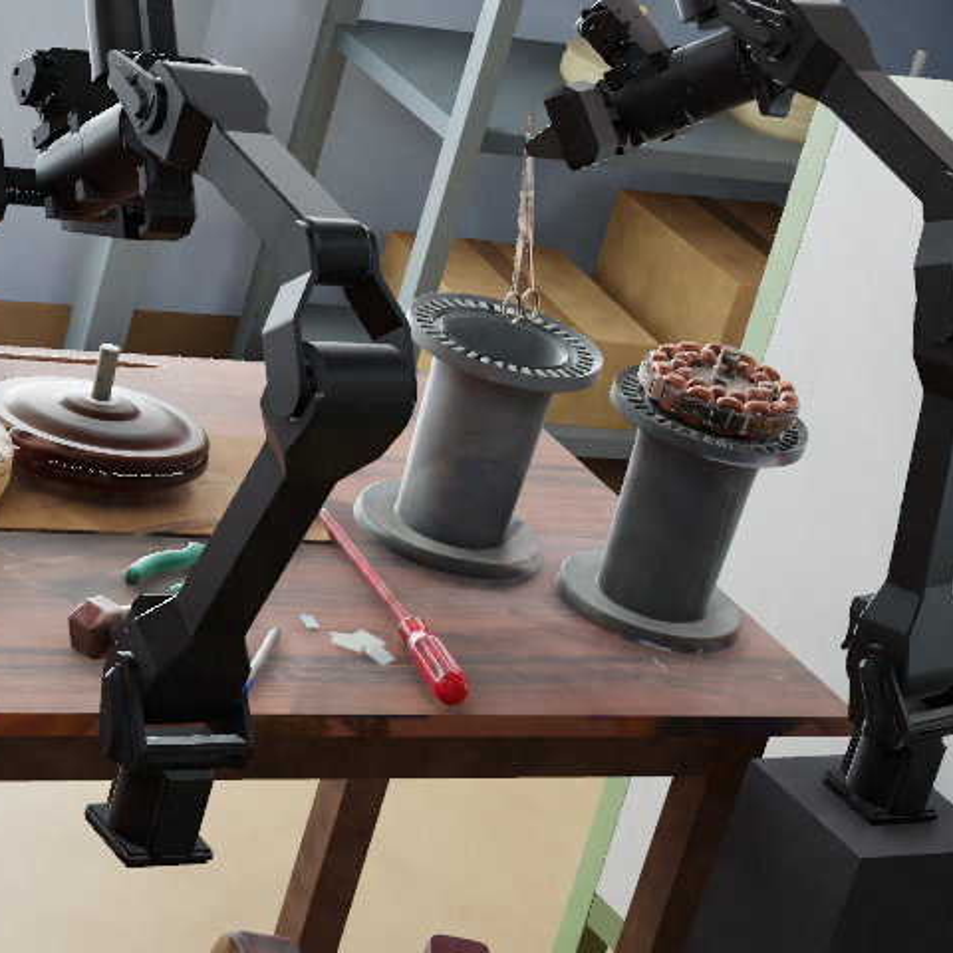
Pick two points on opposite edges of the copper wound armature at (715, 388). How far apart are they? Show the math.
True span ~ 12.4 cm
Opposite edges: (649, 353), (791, 428)
Span in pixels = sqrt((791 - 649)**2 + (428 - 353)**2) = 161 px
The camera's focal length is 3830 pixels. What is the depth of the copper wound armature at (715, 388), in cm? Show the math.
Depth = focal length * true span / span in pixels = 3830 * 12.4 / 161 = 295.0 cm
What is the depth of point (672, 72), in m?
2.843
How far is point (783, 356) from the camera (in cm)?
362.0
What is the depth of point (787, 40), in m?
2.765
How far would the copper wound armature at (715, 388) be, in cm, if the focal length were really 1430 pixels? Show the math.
Depth = focal length * true span / span in pixels = 1430 * 12.4 / 161 = 110.1 cm
